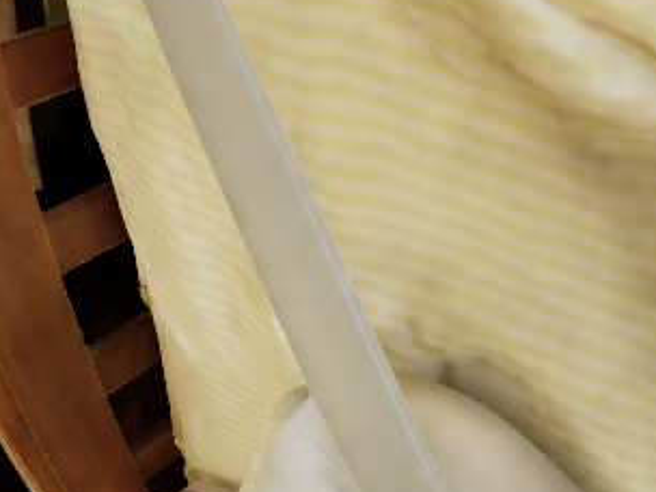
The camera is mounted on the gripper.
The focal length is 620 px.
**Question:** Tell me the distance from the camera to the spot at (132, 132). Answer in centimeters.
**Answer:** Around 22.8 cm.

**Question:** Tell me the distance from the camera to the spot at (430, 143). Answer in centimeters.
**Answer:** Around 14.4 cm.

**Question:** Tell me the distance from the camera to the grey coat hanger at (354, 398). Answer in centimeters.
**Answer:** Around 7.9 cm.

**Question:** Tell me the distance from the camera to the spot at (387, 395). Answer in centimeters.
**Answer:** Around 7.8 cm.

